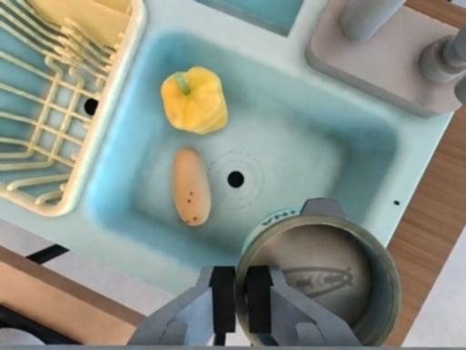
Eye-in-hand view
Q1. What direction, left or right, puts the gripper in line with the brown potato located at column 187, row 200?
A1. left

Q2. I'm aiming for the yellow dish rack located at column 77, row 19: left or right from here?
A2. left

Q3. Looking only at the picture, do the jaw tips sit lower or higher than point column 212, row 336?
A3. higher

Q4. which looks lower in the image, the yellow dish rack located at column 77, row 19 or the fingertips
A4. the fingertips

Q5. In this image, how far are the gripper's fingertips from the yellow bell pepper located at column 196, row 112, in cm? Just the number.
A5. 11.5

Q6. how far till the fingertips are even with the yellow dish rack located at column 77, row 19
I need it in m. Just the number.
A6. 0.073

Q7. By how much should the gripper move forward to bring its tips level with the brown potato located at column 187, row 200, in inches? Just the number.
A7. 3.2

